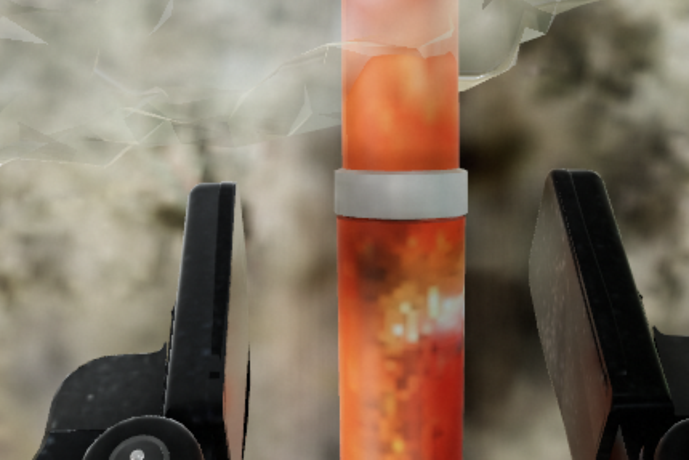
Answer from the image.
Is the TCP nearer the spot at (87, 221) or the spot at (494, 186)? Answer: The spot at (494, 186)
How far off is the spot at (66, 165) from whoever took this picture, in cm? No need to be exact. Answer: 14 cm
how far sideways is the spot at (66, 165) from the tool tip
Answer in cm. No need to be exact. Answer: 5 cm left
